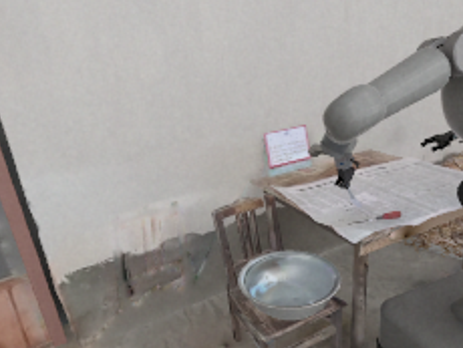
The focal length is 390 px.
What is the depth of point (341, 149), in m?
1.01
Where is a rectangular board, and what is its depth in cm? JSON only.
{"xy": [284, 143], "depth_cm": 184.7}
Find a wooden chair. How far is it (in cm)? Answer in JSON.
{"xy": [258, 322], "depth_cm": 132.4}
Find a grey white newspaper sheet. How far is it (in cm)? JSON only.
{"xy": [419, 178], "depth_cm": 167.7}
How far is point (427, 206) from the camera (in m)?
1.41
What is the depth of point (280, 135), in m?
1.83
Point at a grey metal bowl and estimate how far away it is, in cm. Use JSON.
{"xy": [274, 284], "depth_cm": 152.2}
